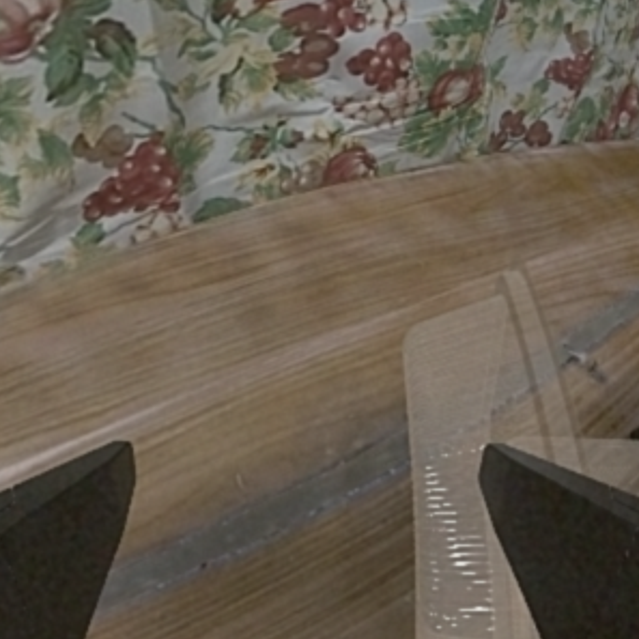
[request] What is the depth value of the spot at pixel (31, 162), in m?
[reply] approx. 0.291 metres
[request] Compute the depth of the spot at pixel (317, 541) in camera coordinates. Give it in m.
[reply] approx. 0.249 metres
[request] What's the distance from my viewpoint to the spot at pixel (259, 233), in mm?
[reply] approx. 422 millimetres
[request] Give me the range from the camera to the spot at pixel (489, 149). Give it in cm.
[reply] approx. 61.2 centimetres
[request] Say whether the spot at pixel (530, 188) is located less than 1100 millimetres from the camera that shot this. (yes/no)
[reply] yes
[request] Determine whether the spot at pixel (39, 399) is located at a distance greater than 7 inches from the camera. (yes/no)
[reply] yes
